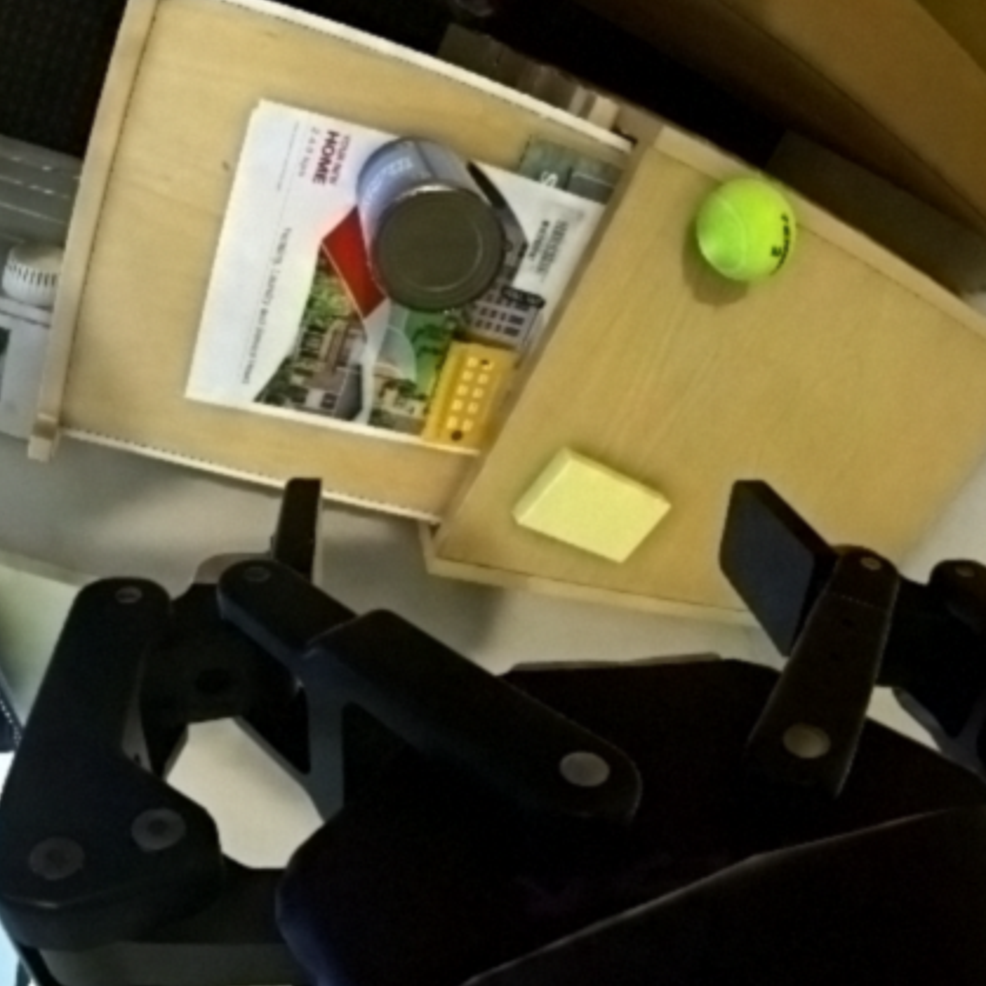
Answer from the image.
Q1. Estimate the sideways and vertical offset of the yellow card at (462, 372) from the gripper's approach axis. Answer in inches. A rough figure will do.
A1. right 1 in, down 3 in

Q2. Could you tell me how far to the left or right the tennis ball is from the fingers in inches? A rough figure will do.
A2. right 8 in

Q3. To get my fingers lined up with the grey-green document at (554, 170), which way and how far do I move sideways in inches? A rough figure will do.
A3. right 3 in

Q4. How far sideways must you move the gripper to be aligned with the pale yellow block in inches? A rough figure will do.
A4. right 5 in

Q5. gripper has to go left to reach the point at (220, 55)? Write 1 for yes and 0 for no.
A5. 1

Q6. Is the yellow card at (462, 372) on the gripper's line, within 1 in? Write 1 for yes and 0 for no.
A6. 0

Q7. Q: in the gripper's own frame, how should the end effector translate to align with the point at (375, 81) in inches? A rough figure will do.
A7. left 1 in, up 5 in

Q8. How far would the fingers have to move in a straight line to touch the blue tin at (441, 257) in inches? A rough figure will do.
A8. 10 in

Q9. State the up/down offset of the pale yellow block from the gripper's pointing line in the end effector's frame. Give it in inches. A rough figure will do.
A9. down 7 in

